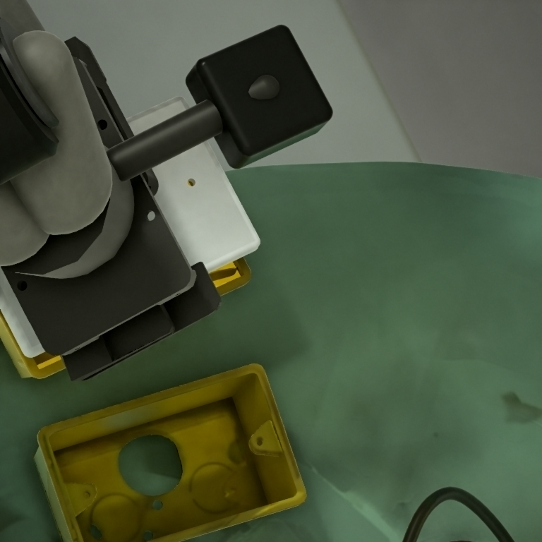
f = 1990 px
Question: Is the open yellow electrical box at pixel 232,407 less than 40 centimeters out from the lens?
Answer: No

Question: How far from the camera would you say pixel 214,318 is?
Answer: 94.0 centimeters

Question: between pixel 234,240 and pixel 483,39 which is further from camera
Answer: Pixel 483,39

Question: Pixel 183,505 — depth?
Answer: 91.0 centimeters

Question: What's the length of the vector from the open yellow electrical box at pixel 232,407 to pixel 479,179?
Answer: 17.6 centimeters

